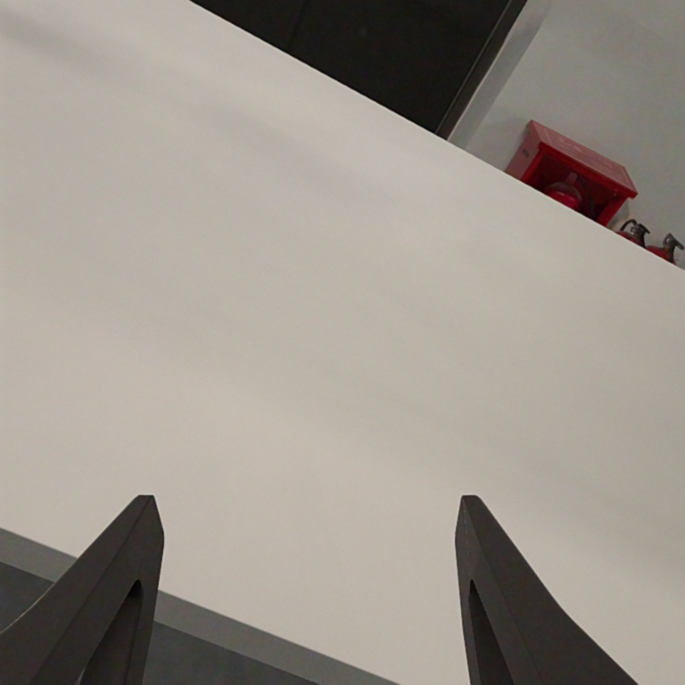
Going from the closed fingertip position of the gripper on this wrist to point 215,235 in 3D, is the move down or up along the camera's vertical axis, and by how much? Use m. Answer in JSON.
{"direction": "up", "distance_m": 0.112}

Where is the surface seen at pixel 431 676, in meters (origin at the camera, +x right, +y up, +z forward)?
(0.040, -0.150, 0.290)

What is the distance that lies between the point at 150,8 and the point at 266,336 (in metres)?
0.545

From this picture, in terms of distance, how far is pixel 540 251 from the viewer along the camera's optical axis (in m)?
0.742

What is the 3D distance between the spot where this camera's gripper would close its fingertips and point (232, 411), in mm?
233

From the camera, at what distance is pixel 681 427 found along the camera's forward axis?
0.578 meters

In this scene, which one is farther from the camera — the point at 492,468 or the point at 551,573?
the point at 492,468

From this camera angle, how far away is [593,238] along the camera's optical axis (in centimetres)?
86.7

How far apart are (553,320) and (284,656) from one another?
1.444 ft

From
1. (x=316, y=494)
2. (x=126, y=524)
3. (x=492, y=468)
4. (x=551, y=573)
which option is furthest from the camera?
(x=492, y=468)

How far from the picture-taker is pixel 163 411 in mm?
331

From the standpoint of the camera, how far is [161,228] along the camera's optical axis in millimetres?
446

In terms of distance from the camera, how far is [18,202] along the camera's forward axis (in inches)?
15.71

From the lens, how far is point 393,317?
0.496m

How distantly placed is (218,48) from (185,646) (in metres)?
0.827

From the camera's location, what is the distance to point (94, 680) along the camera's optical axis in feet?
0.354

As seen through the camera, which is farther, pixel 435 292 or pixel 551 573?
pixel 435 292

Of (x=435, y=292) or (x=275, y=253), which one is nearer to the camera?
(x=275, y=253)

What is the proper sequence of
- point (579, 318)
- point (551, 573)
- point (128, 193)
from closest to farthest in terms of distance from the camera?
point (551, 573) → point (128, 193) → point (579, 318)

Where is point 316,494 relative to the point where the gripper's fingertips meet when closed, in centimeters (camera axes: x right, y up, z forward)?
(-0.7, -4.6, 21.0)

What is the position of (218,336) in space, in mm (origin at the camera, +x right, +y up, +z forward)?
(-76, 4, 391)

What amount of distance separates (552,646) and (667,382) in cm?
62.5

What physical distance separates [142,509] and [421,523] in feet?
0.857

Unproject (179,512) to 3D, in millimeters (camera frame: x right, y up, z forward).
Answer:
(-74, -77, 293)

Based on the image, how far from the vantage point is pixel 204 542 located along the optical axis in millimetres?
288

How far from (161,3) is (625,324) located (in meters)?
0.663

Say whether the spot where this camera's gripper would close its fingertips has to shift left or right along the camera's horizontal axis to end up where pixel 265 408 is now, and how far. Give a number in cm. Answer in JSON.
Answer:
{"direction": "left", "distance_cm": 3.7}
